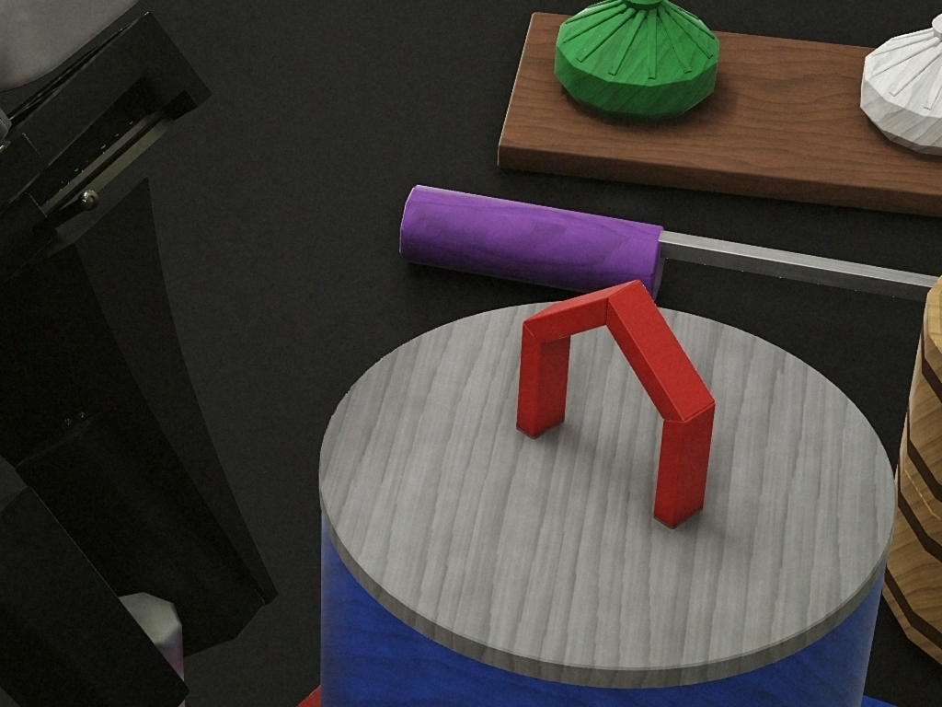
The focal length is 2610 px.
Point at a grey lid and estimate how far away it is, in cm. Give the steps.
Pixel: (678, 473)
Opposite edges: (336, 551), (878, 437)
Apparent size = √((878 - 336)² + (551 - 437)²) = 554 px
Actual size ≈ 8.6 cm
Depth = focal length · actual size / apparent size = 2610 · 8.6 / 554 = 40.5 cm
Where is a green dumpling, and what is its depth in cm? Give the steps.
Pixel: (642, 47)
Opposite edges: (554, 61), (717, 61)
Apparent size = 717 - 554 = 163 px
Actual size ≈ 4.4 cm
Depth = focal length · actual size / apparent size = 2610 · 4.4 / 163 = 70.5 cm
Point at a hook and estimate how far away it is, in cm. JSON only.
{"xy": [485, 231], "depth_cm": 65.0}
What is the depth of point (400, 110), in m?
0.724
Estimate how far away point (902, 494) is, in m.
0.545
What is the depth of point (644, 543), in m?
0.376
